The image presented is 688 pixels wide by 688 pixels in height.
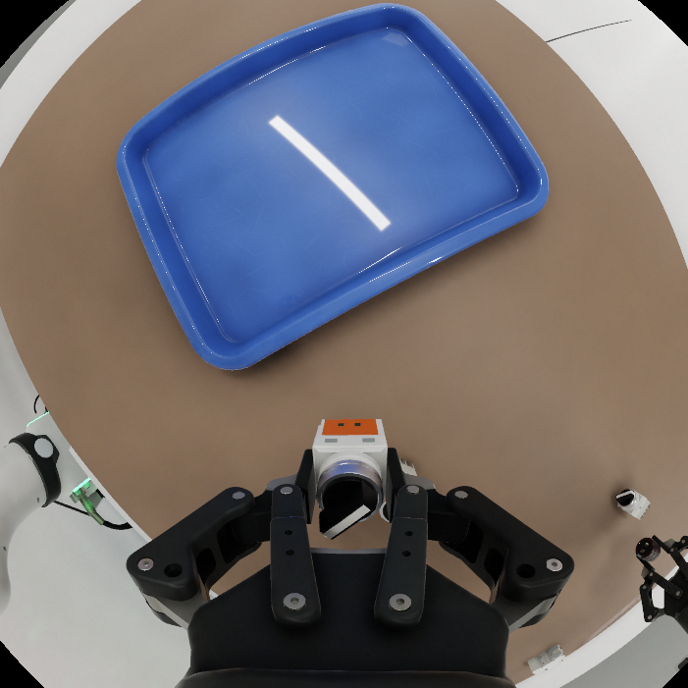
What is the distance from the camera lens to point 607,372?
0.821 ft

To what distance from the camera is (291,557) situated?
72 mm

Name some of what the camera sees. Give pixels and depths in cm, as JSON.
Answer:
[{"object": "white switch", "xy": [344, 463], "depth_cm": 12.5}, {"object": "blue tray", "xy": [215, 174], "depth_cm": 23.4}]

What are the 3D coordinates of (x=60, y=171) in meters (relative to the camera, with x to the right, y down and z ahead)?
(-0.354, -0.218, 0.233)

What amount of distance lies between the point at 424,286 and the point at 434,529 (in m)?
0.188

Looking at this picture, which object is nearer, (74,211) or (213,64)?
(213,64)

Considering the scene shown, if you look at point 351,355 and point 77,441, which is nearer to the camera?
point 351,355

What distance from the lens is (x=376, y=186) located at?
233 mm

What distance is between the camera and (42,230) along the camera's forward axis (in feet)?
0.801

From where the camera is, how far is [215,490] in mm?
280

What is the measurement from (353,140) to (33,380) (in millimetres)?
480

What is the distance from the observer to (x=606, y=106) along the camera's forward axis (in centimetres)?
20.4

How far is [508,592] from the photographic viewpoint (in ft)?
0.192

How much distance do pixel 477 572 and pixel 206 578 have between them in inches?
3.87

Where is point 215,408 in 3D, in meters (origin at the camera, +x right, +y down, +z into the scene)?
(-0.118, 0.058, 0.266)

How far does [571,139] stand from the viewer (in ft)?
0.709

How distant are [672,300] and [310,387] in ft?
1.477
